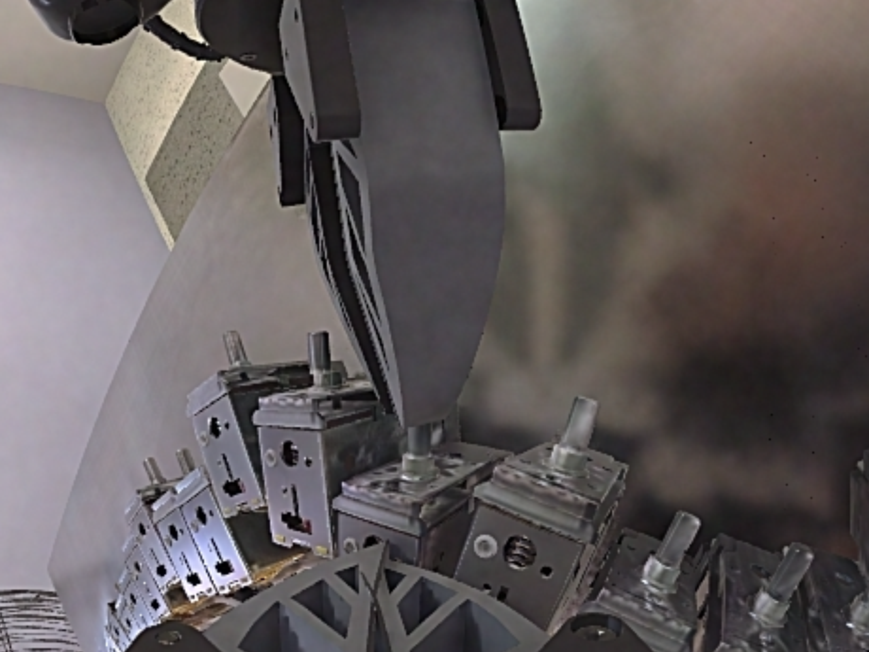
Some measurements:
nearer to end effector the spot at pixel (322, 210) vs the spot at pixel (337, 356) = spot at pixel (322, 210)
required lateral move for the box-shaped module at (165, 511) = left
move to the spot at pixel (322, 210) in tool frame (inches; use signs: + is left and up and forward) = +0.4, +3.2, +0.5
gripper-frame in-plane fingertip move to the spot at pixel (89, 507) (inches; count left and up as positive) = +9.7, -3.8
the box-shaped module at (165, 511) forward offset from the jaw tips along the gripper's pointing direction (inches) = 2.3
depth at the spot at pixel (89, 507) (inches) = 15.2
